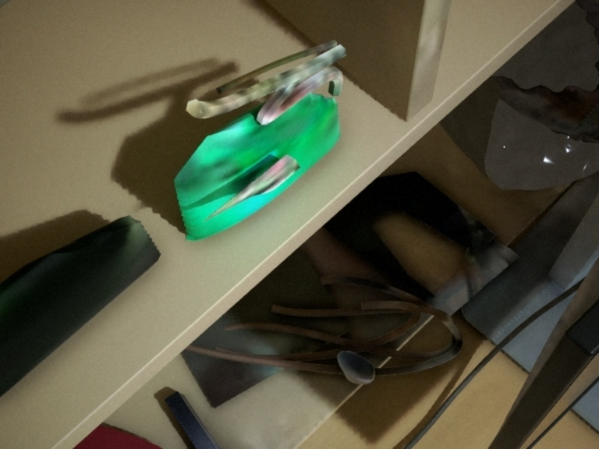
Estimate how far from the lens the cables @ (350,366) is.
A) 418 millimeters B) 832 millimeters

B)

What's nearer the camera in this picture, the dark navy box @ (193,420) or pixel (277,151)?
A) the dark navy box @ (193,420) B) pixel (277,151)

B)

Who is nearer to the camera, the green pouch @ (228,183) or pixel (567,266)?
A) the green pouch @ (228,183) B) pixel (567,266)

A)

